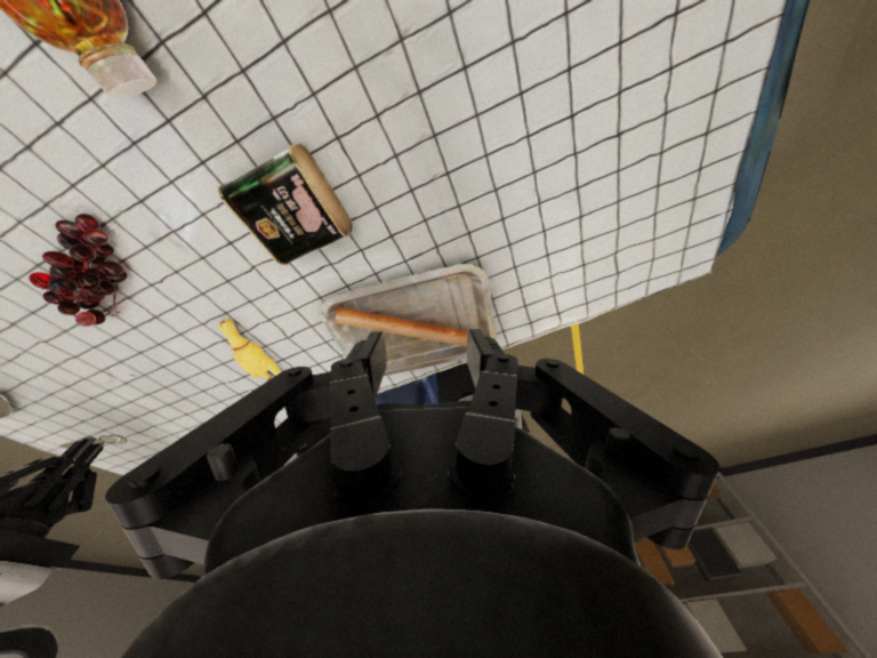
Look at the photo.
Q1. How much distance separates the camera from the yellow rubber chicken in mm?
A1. 435

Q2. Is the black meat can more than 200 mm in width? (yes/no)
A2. No

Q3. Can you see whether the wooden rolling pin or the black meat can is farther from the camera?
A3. wooden rolling pin

